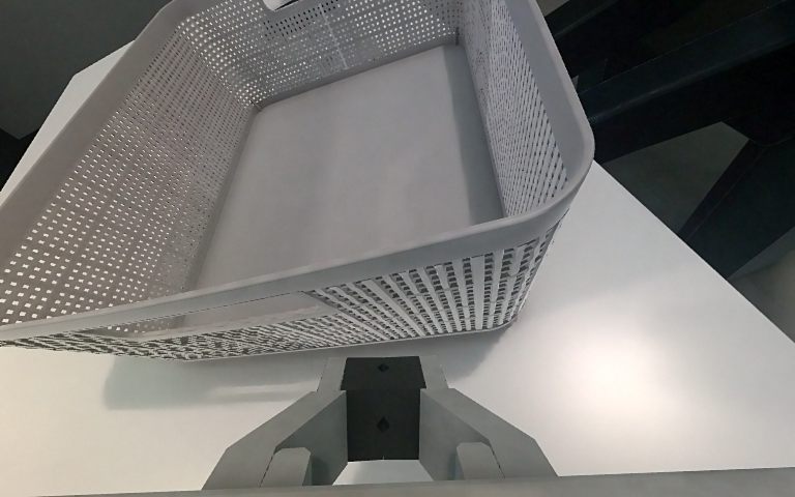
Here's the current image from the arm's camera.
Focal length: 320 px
What is the two-direction offset between the gripper axis and the spot at pixel (458, 307)?
Options: 3.3 cm left / 0.3 cm up | 3.3 cm right / 0.3 cm up
3.3 cm right / 0.3 cm up
How far does the hand need to go straight ahead to be even with the spot at pixel (33, 382)?
Options: 20.0 cm | 13.8 cm
20.0 cm
what depth is the spot at pixel (458, 307) at
Options: 13.7 cm | 28.0 cm
13.7 cm
Relative to the TCP, is the spot at pixel (251, 16) off to the right?
Options: Yes | No
No
